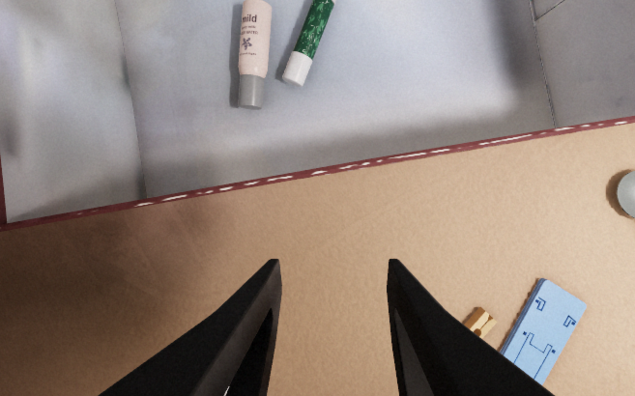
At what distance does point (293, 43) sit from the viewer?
226mm

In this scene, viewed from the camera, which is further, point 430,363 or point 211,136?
point 211,136

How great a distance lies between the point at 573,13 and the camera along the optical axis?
0.586 feet

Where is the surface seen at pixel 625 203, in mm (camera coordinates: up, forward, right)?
(-3, 222, 230)

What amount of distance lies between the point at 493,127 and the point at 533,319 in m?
0.141

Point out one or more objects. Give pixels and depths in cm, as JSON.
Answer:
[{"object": "blue rectangular block", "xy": [545, 325], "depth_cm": 23.2}, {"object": "pink lotion tube", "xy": [252, 52], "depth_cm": 20.9}]

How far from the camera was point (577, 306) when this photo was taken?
0.229 meters

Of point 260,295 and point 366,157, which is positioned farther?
point 366,157

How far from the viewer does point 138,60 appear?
0.233m

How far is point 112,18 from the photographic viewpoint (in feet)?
0.738

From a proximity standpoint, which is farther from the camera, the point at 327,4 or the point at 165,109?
the point at 165,109

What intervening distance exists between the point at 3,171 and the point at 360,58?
0.202 metres

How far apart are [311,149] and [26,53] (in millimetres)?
157

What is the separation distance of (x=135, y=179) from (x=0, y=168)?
88mm

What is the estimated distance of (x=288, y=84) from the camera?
0.751 feet

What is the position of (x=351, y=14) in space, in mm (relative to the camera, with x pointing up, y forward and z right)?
(137, 221, 26)

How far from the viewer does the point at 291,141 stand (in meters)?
0.233

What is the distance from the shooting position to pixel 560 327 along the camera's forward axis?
23.1cm
